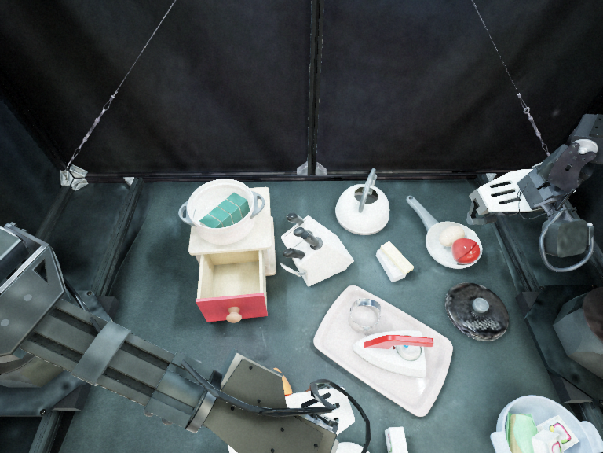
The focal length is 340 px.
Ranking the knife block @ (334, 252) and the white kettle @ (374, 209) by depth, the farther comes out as the white kettle.
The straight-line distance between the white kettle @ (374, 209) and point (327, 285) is 190 mm.
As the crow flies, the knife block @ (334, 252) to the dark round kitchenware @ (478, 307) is 288 mm.
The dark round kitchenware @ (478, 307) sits 627 mm from the camera.
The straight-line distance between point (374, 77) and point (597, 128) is 389 mm.
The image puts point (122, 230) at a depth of 742 mm.
